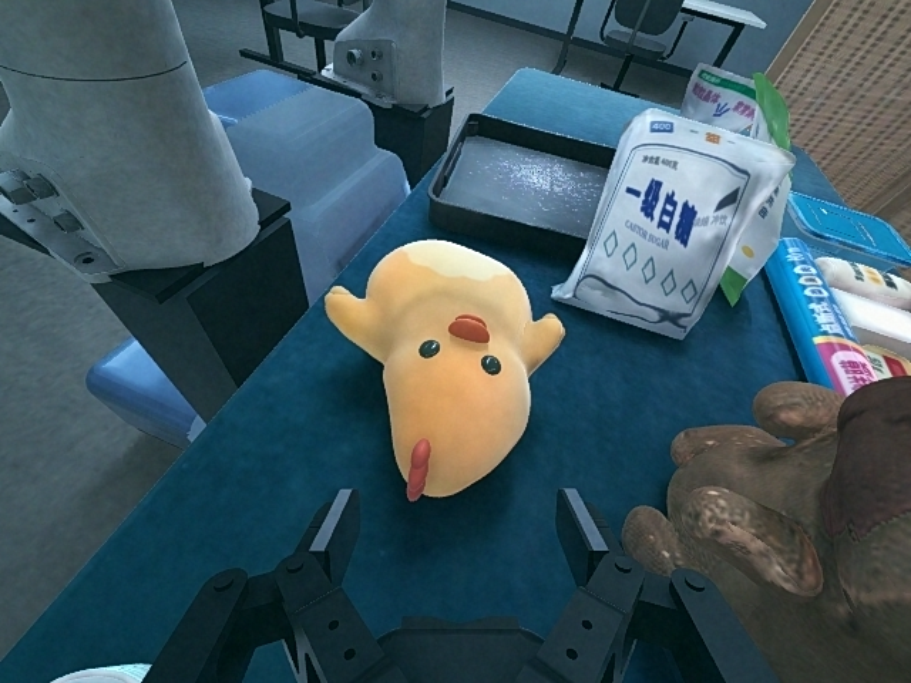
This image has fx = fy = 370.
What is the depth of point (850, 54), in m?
0.799
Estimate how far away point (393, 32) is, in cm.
56.5
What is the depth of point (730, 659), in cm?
8.6
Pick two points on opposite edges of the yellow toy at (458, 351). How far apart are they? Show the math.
True size ~ 15.0 cm
Edges: (411, 243), (505, 456)
Apparent size = sqrt((505 - 411)**2 + (456 - 243)**2) = 233 px
